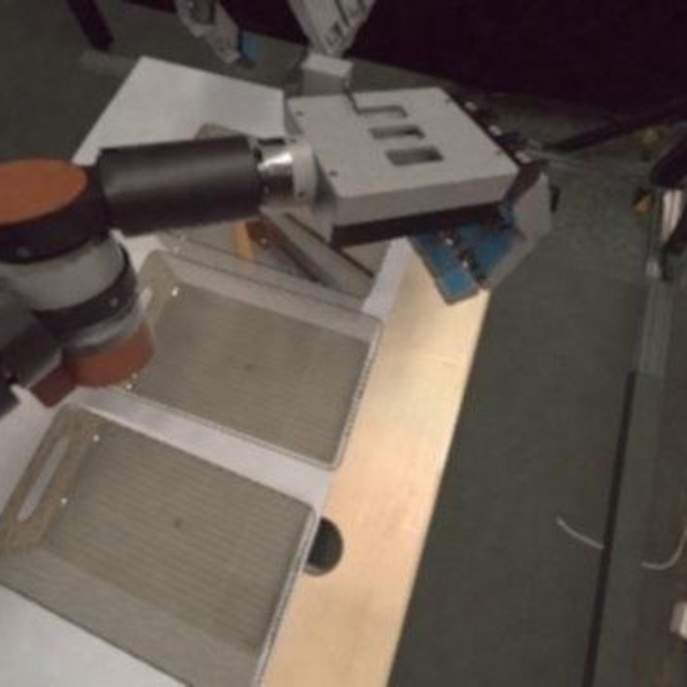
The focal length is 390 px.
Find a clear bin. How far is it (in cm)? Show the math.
Pixel: (203, 542)
Opposite edges: (13, 492), (286, 607)
Span in pixels = √((286 - 13)² + (607 - 492)²) = 296 px
Real span ≈ 27.6 cm
Depth = focal length · real span / span in pixels = 390 · 27.6 / 296 = 36.4 cm
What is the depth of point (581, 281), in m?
1.18
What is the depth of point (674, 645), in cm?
89.4
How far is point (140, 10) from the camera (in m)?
1.65
